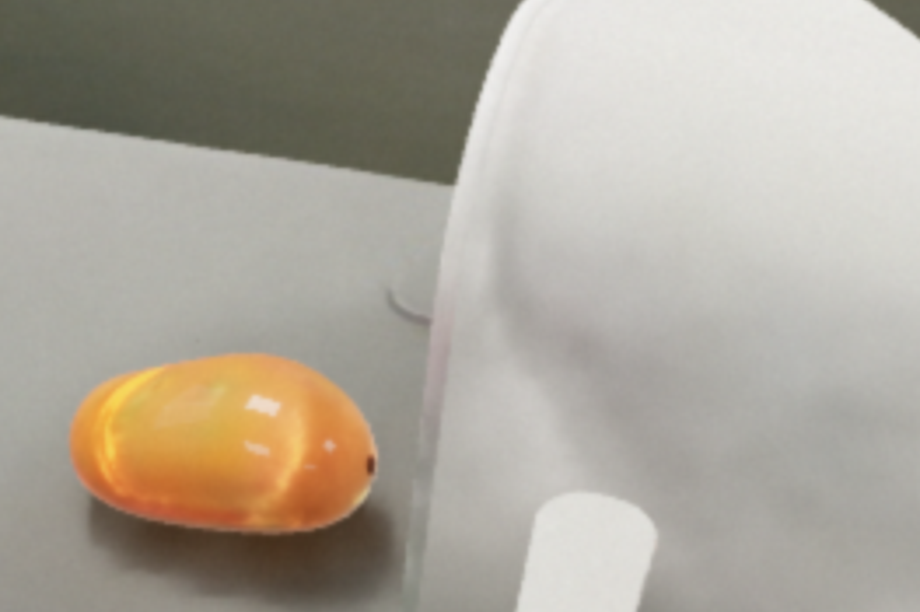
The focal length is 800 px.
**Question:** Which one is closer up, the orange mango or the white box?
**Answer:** The nearer to the camera, of the orange mango and the white box, is the white box.

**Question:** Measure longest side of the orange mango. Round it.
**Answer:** The estimate for the length of the orange mango is 11 cm.

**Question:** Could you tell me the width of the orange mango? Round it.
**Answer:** The orange mango is approximately 6 cm in width.

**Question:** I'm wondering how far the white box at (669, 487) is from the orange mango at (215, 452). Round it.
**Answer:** As the crow flies, the orange mango at (215, 452) to the white box at (669, 487) is 18 cm.

